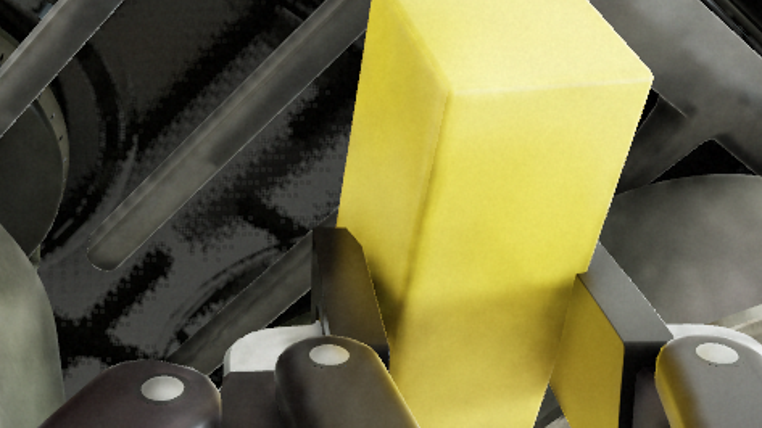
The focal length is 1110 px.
Query: How much reach is still needed along the approach axis to get level with the stove grate near (716, 71)? I need it in millimeters.
Result: 122 mm
Query: Should you shift left or right to be lined up with the stove grate near (716, 71)?
Result: right
